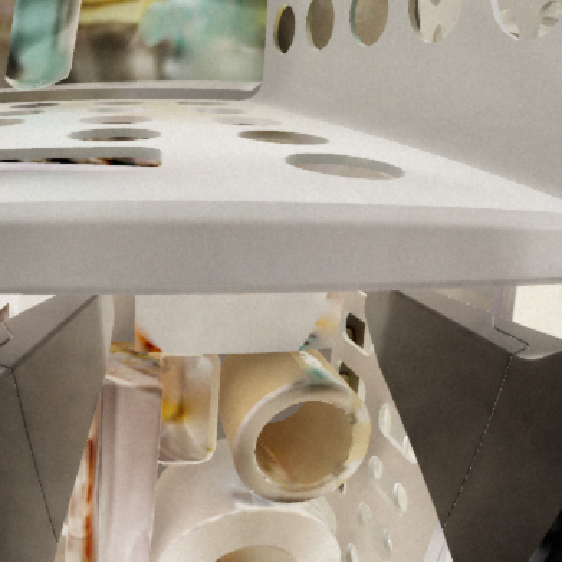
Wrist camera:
depth order the white perforated basket at <499, 145> vs the small beige tape roll at <263, 454> - farther ... small beige tape roll
the point at <22, 400> depth value (centimetres) ... 6.0
distance from camera to the point at <302, 531> (centimetres) ... 14.3
nearer the camera, the point at <207, 71> or the point at <105, 265> ... point at <105, 265>
range to the point at <523, 421> (centimetres) ... 6.6
